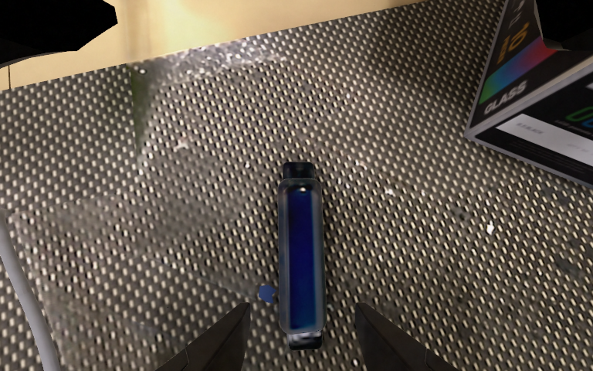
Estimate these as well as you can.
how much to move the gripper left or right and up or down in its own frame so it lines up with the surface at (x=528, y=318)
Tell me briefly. You'd move 14.9 cm right and 3.4 cm down.
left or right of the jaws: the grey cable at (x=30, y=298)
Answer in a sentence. Measured against the claw, the grey cable at (x=30, y=298) lies left.
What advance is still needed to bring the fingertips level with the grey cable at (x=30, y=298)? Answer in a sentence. The axial distance from the jaws to the grey cable at (x=30, y=298) is 1.4 cm.
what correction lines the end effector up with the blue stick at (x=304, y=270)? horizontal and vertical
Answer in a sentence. The end effector points straight at the blue stick at (x=304, y=270) after shifting 0.2 cm right and 0.4 cm up.
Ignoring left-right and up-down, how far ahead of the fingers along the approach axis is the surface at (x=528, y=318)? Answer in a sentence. Along the tool axis, the surface at (x=528, y=318) sits beyond the tool tip by 4.4 cm.
